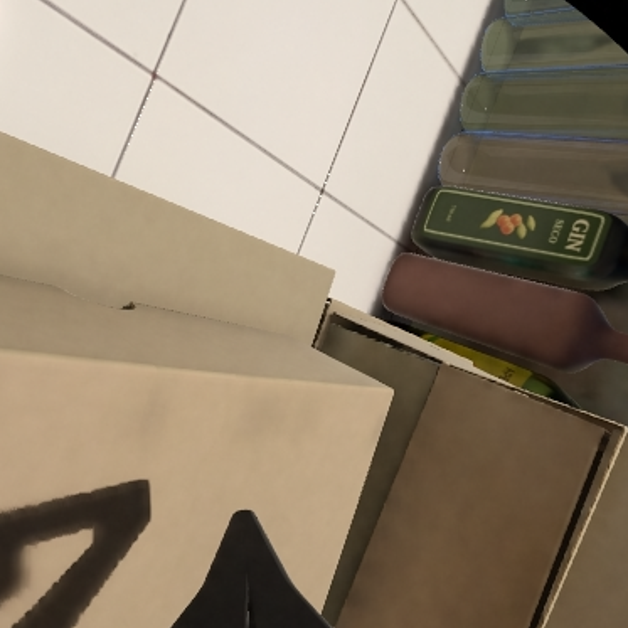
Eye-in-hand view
- Distance from the reddish-brown bottle at 569,325 to the dark green gin bottle at 495,228? Measure in m. No need to be exact.
= 0.12
- Does the dark green gin bottle at 495,228 or the surface at 149,409 sit farther from the camera?
= dark green gin bottle at 495,228
- Estimate how far from the lens the reddish-brown bottle at 569,325 is. Measure in m. No need to be exact.
= 0.49
- The surface at 477,396 or the box at 44,218: which one is nearer the camera?
= box at 44,218
- Of the two, the surface at 241,585 and the surface at 164,548, which one is farther back?
= surface at 164,548
- How far is the surface at 396,443 from me, looking through this camera? Measure in m. No need to be exact.
= 0.27
- How much distance separates the camera from the surface at 172,507? Measure in m. No need to be exact.
= 0.15
